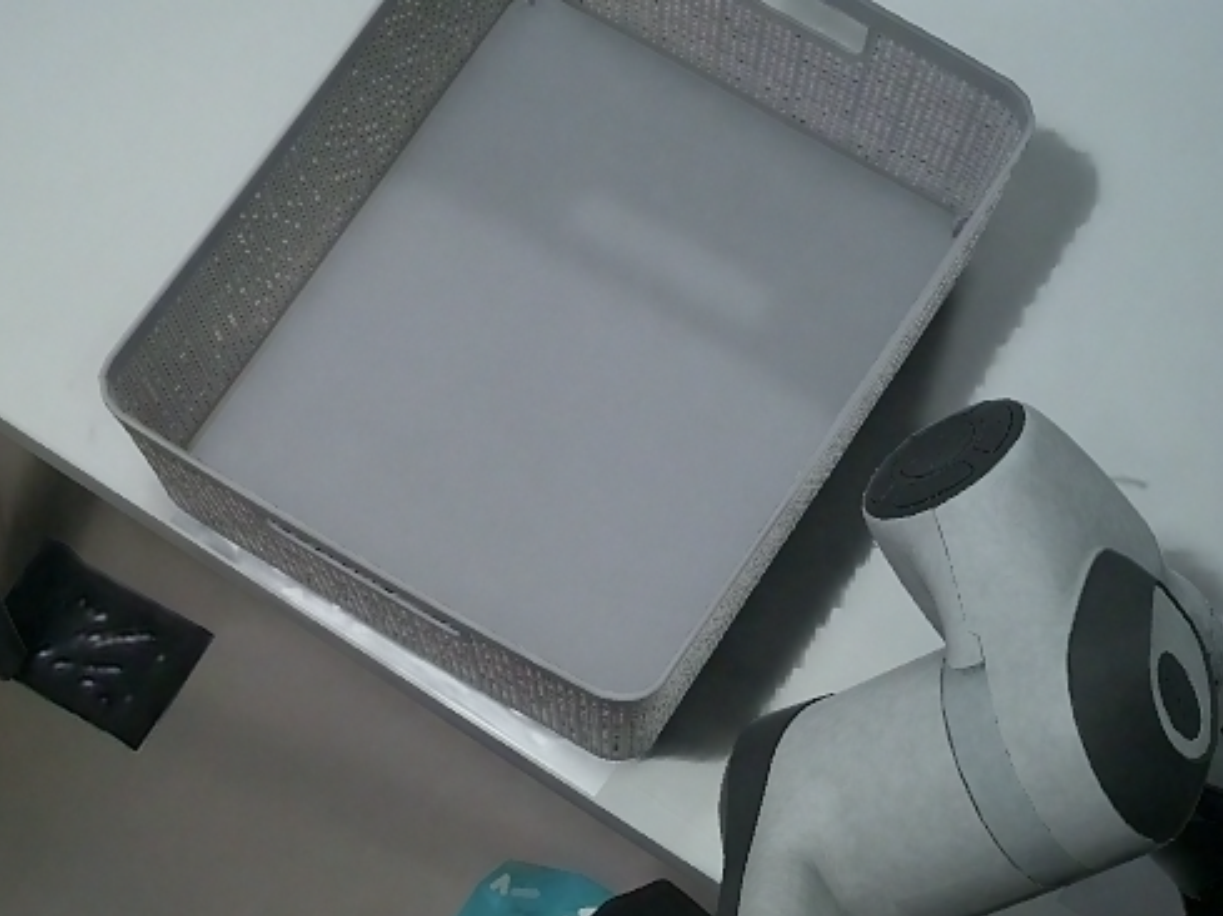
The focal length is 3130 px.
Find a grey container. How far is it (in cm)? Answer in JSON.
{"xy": [561, 444], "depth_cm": 144.3}
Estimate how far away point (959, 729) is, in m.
1.097
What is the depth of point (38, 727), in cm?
218.7
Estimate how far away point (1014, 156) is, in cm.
136.2
